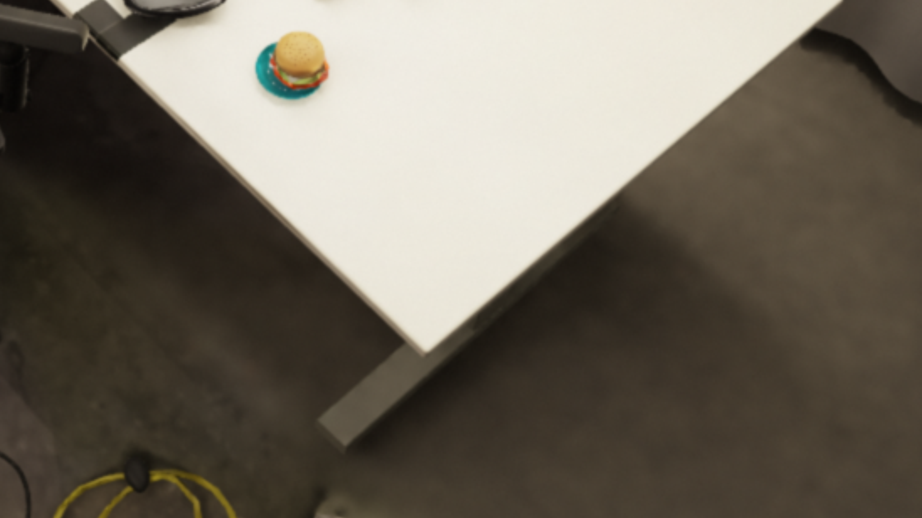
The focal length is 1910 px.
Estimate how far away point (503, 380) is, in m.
3.321
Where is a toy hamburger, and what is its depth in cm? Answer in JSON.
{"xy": [305, 52], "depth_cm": 264.5}
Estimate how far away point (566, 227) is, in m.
2.603
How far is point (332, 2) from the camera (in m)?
2.790
